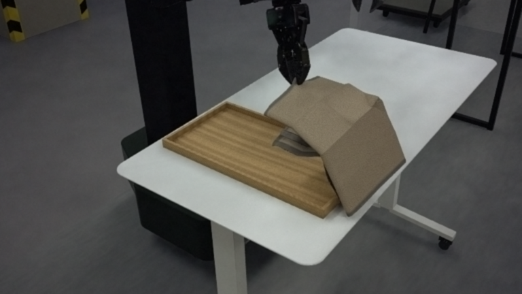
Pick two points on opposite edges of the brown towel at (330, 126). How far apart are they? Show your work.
Real size ≈ 30.4 cm
Edges: (289, 87), (387, 179)
Size in pixels = √((387 − 289)² + (179 − 87)²) = 134 px
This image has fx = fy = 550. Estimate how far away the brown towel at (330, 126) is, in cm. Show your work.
Depth = focal length × real size ÷ size in pixels = 550 × 30.4 ÷ 134 = 124.8 cm
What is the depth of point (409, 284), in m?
2.075
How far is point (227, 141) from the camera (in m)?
1.450
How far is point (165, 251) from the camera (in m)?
2.237
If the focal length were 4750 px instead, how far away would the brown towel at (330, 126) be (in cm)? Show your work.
Depth = focal length × real size ÷ size in pixels = 4750 × 30.4 ÷ 134 = 1077.6 cm
